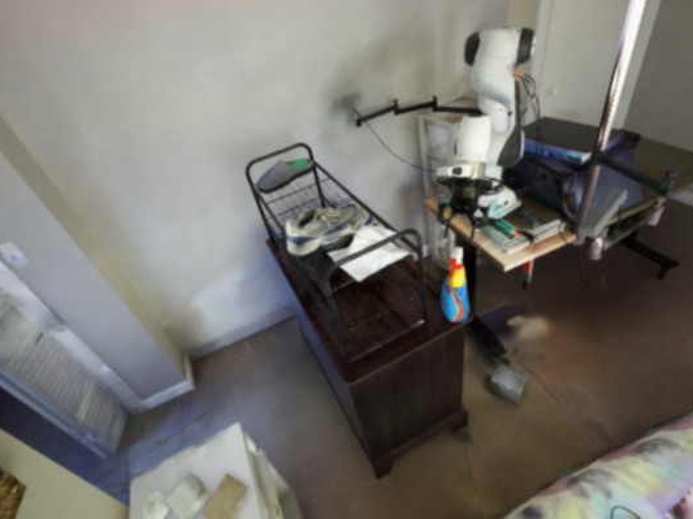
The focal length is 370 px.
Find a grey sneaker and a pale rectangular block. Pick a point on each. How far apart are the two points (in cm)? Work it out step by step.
Grey sneaker: at (317, 220), depth: about 109.3 cm
Pale rectangular block: at (191, 501), depth: about 101.9 cm
Difference across the image: about 85.1 cm
Depth difference = 109.3 - 101.9 = 7.4 cm
Distance = sqrt(difference across the image^2 + depth difference^2) = sqrt(85.1^2 + 7.4^2) = 85.4 cm
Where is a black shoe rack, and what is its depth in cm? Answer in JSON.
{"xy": [392, 238], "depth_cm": 95.3}
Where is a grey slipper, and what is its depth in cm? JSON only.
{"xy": [274, 182], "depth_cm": 145.8}
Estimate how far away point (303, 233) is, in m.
1.08
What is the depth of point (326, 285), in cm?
93.9
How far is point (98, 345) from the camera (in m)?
1.79
